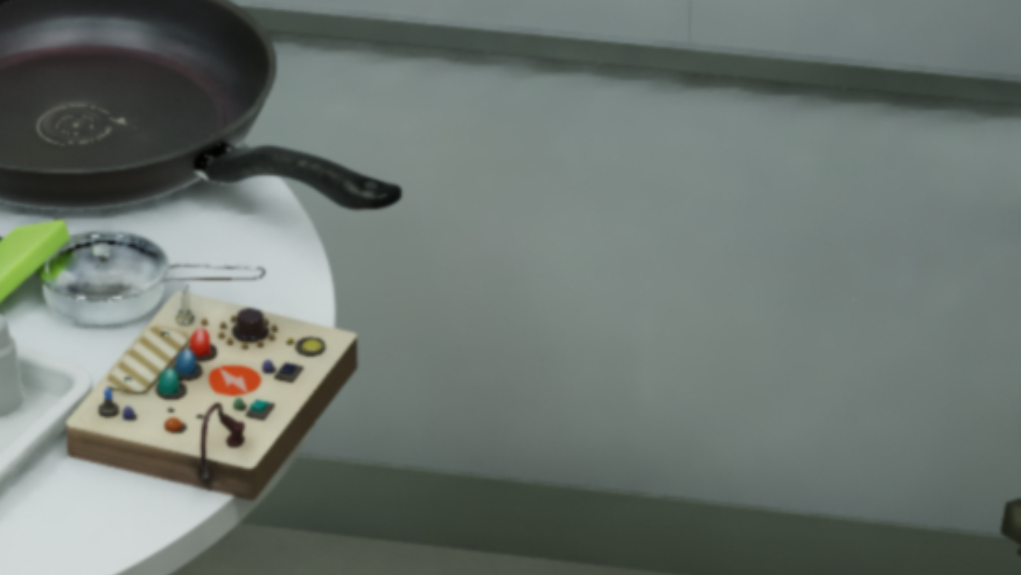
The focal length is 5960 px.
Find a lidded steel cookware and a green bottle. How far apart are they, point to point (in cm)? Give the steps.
Lidded steel cookware: pixel (137, 258), depth ≈ 449.7 cm
Green bottle: pixel (21, 262), depth ≈ 448.2 cm
Difference across the image ≈ 8.7 cm
Depth difference = 449.7 − 448.2 = 1.5 cm
Total distance = √(difference across the image² + depth difference²) = √(8.7² + 1.5²) = 8.8 cm
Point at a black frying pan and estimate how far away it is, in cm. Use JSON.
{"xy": [178, 107], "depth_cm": 473.3}
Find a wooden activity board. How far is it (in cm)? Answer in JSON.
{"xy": [221, 420], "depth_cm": 427.9}
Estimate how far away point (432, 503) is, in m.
5.458
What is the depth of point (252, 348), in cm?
439.3
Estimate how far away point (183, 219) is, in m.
4.603
